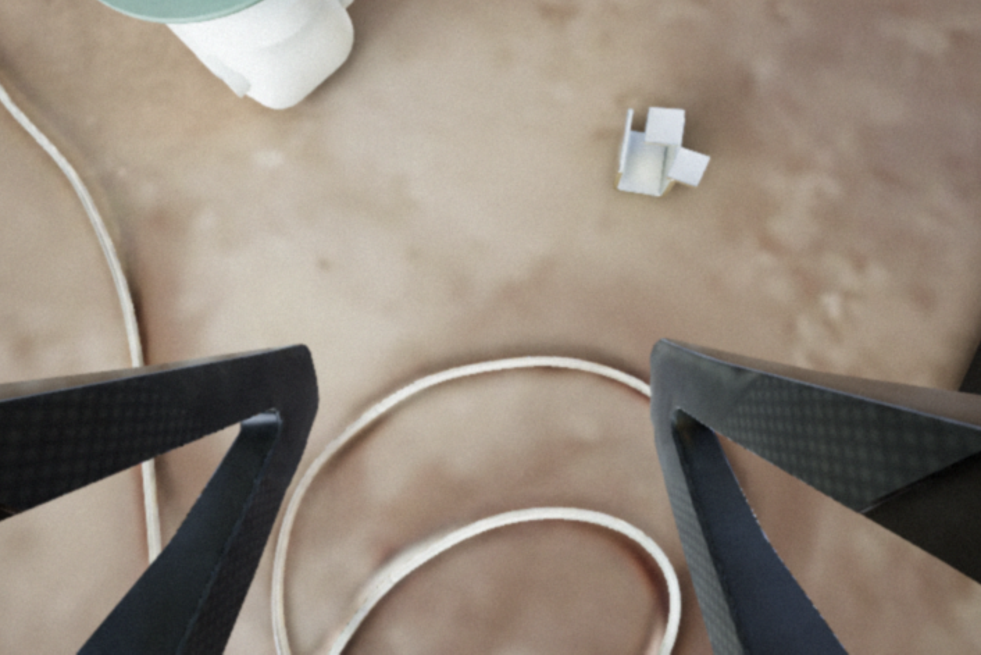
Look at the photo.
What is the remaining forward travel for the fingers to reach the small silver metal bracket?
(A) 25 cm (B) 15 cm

B

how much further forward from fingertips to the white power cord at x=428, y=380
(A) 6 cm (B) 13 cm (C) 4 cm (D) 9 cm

D

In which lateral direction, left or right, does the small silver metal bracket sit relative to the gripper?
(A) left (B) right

B

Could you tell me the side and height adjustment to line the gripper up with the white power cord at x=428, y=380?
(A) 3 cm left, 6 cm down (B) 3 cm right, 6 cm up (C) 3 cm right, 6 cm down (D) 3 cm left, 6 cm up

A

